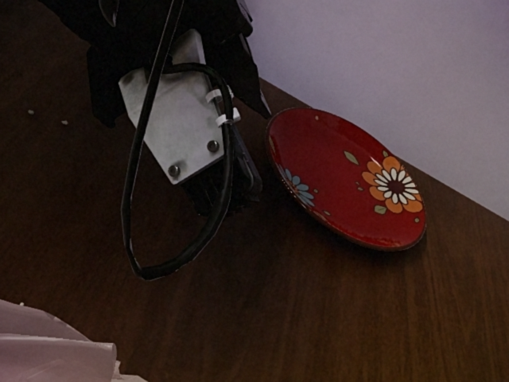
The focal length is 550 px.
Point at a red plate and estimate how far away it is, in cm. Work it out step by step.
Location: (316, 144)
Edge pixels: (271, 119), (420, 239)
Size in the image = sqrt((420 - 271)^2 + (239 - 119)^2) = 191 px
Physical size ≈ 15.9 cm
Distance = focal length * physical size / size in the image = 550 * 15.9 / 191 = 45.8 cm
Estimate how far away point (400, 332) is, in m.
0.39
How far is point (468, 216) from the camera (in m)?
0.56
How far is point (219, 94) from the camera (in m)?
0.26
